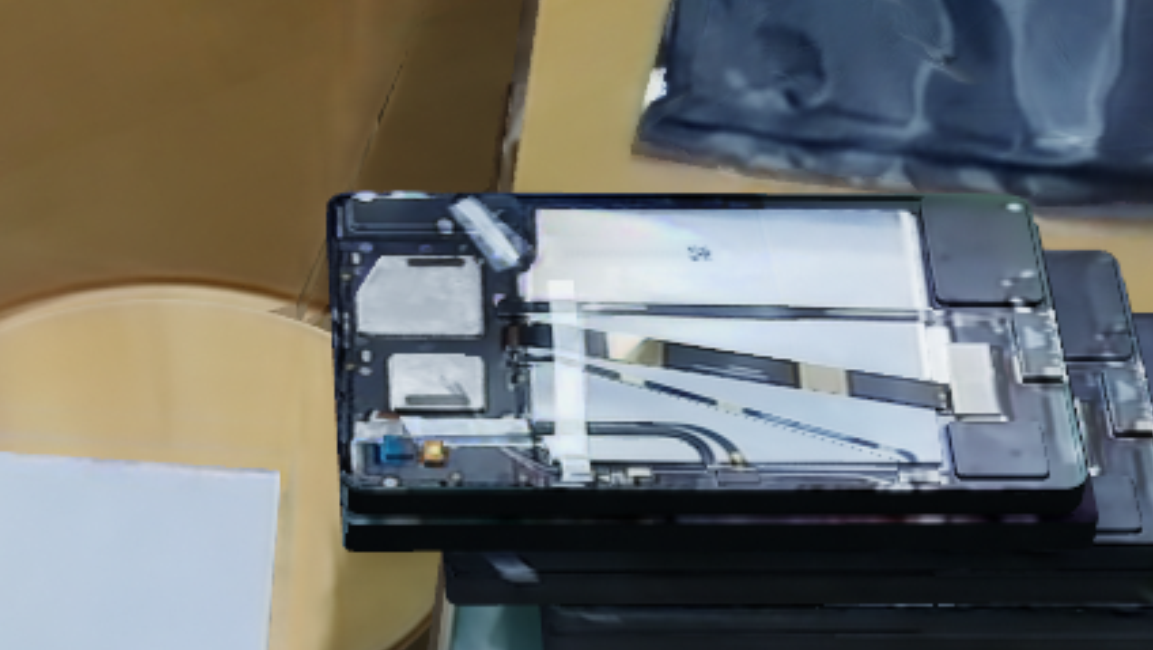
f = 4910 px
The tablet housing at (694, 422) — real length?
about 0.24 m
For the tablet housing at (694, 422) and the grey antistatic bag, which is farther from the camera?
the grey antistatic bag
